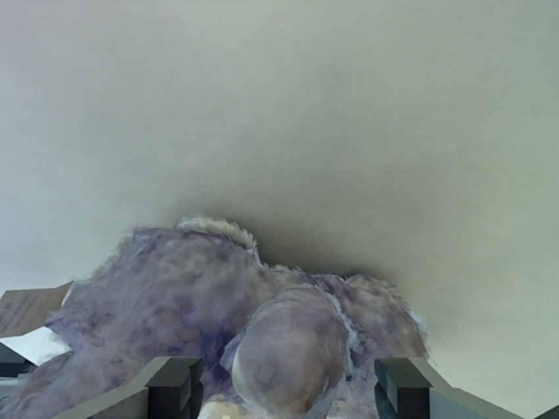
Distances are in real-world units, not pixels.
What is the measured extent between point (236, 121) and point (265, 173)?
3.6cm

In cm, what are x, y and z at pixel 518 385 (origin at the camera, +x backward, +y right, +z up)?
(-35.6, 36.3, -26.7)

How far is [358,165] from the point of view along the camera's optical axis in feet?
0.502

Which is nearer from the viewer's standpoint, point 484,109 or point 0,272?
point 484,109

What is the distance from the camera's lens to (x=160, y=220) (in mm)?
186

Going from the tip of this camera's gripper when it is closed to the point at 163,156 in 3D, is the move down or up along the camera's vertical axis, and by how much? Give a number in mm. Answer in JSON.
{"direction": "up", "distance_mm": 89}

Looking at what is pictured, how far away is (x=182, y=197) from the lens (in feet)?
0.568

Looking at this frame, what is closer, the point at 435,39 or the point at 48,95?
the point at 435,39

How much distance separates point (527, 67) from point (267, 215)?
0.164m

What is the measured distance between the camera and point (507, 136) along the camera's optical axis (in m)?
0.138

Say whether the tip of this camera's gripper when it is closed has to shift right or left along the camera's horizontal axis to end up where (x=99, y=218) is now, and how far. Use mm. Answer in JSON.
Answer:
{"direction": "left", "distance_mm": 136}

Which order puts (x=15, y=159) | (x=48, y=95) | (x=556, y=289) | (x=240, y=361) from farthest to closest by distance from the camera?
(x=556, y=289) > (x=15, y=159) > (x=48, y=95) > (x=240, y=361)

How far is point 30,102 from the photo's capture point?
13.9 cm

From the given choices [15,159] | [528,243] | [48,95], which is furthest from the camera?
[528,243]

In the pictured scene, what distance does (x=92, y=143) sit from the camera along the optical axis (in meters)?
0.152

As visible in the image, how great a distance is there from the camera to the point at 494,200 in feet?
0.537

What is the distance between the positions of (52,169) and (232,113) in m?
0.126

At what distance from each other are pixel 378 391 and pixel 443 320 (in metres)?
0.239

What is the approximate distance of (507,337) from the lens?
27.3 centimetres

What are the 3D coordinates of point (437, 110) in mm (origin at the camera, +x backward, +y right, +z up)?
(-131, 87, 54)

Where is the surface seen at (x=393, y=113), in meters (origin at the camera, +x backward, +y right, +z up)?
(-0.133, 0.064, 0.053)

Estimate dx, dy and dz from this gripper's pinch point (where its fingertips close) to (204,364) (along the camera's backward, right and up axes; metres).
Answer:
(-0.029, -0.036, -0.013)

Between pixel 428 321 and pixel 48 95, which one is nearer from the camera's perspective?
pixel 48 95

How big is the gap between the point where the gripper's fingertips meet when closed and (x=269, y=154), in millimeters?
114

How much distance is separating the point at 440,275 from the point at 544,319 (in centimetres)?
15.5

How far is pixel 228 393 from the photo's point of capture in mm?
130

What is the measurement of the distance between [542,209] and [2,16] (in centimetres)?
32.9
